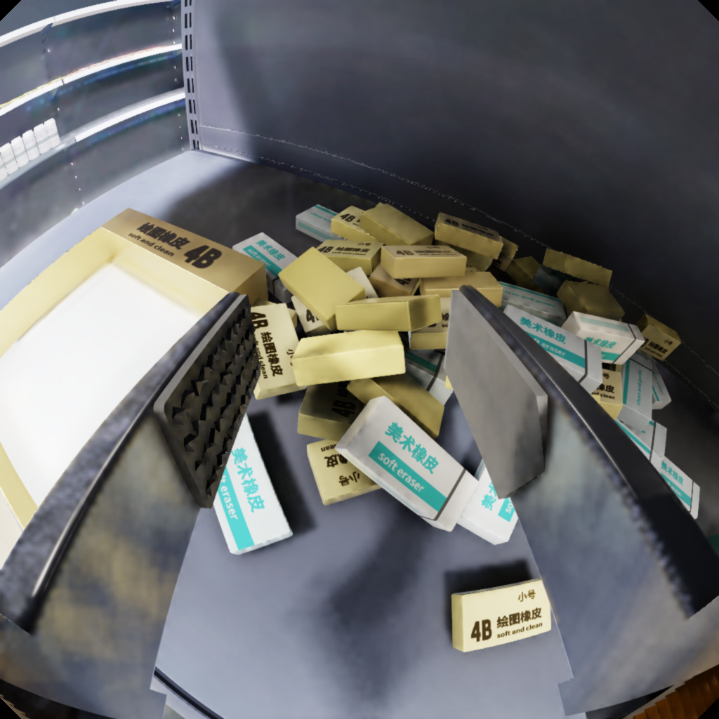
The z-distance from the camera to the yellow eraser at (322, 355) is 10.9 centimetres.
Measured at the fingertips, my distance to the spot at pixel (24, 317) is 20.4 centimetres.
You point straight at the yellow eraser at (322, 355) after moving 0.9 centimetres to the left and 1.4 centimetres down.
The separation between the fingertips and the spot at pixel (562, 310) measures 12.5 centimetres.
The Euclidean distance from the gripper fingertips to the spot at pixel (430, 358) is 6.1 centimetres.
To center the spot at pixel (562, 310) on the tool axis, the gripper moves 10.9 centimetres to the right and 1.5 centimetres down.
